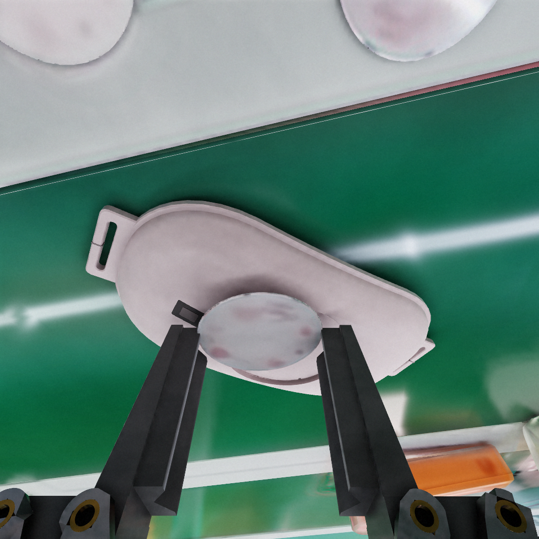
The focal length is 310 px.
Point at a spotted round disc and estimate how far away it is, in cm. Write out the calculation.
Pixel: (273, 333)
Opposite edges: (196, 331), (320, 331)
Apparent size = 320 - 196 = 124 px
Actual size ~ 4.9 cm
Distance = focal length * actual size / apparent size = 310 * 4.9 / 124 = 12.2 cm
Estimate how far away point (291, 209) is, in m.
0.138
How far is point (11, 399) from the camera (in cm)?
23.0
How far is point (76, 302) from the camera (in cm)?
17.0
